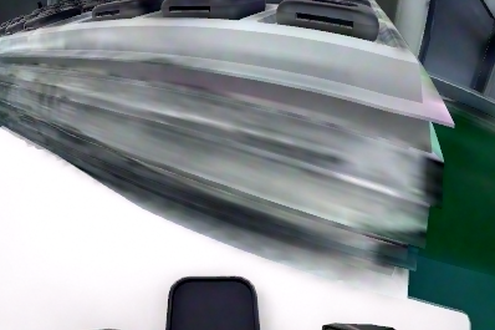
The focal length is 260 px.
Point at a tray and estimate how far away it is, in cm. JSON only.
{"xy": [239, 158], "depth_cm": 9.9}
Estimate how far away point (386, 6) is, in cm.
32.1
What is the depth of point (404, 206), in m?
0.075
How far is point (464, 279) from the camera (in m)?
0.106
